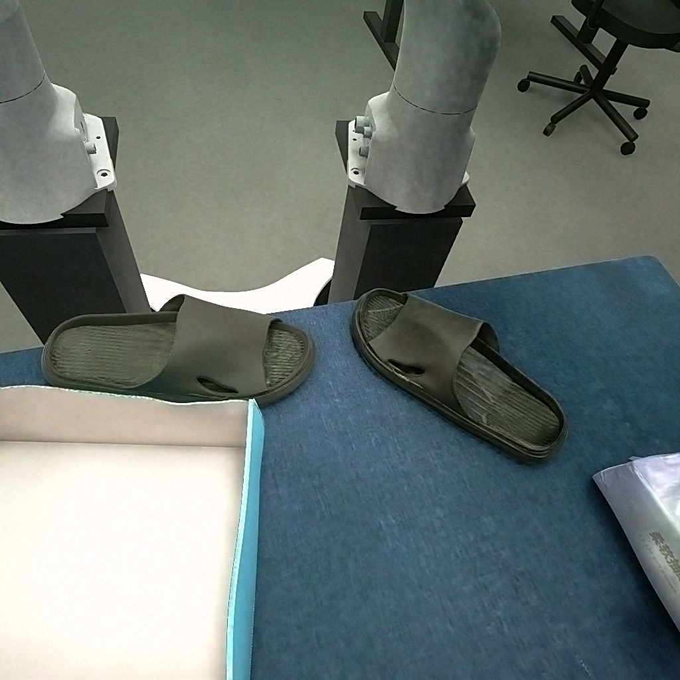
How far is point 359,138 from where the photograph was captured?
749mm

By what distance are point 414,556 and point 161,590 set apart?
0.717 ft

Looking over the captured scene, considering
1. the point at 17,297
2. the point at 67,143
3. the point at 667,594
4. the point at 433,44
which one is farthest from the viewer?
the point at 17,297

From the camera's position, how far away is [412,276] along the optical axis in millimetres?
798

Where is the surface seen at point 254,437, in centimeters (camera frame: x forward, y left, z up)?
(38.5, 6.8, -7.8)

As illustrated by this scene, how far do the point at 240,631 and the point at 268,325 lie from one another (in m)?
0.28

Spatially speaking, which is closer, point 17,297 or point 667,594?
point 667,594

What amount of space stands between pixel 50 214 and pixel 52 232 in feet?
0.09

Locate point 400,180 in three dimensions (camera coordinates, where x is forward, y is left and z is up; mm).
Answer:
(653, -81, 214)

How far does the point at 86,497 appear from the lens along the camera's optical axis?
0.43 m

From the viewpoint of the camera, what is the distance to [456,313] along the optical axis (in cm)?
53.7

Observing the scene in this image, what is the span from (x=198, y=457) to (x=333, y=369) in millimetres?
169

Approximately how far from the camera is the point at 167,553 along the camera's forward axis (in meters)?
0.41

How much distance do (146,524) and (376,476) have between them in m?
0.21

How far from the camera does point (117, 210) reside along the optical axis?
742 millimetres

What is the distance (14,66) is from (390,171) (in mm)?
426

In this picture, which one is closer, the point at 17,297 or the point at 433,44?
the point at 433,44

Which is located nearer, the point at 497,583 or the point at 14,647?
the point at 14,647

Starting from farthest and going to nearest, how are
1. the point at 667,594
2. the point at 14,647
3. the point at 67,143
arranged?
the point at 67,143 → the point at 667,594 → the point at 14,647

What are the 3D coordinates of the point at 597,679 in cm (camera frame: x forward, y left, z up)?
(40.7, -21.6, -28.4)

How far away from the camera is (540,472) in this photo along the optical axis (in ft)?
1.65

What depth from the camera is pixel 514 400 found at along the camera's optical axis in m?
0.53

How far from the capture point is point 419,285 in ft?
2.69
